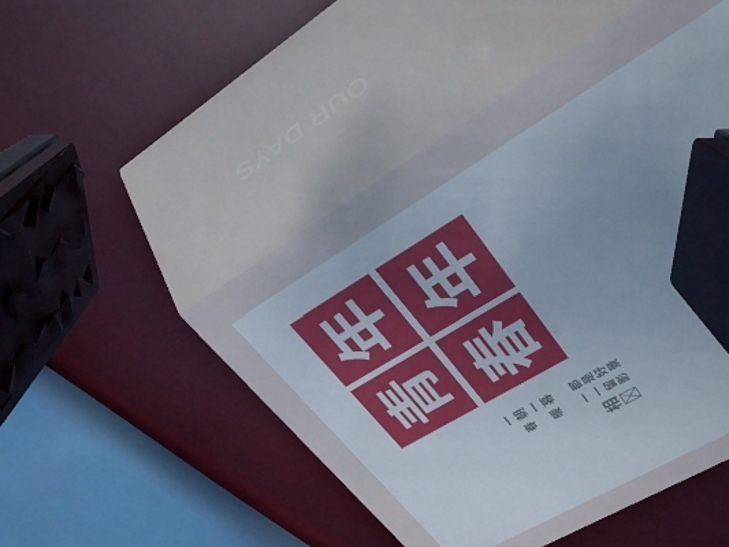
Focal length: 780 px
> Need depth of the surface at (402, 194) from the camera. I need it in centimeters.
Approximately 19.5 cm.
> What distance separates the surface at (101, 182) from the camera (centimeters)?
Approximately 23.1 cm.
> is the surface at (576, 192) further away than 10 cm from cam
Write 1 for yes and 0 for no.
1
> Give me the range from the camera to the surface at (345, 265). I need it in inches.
Approximately 8.1 in.
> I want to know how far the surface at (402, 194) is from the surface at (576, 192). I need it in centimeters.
Approximately 4.3 cm.
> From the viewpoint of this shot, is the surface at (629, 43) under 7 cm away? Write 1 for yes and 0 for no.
0
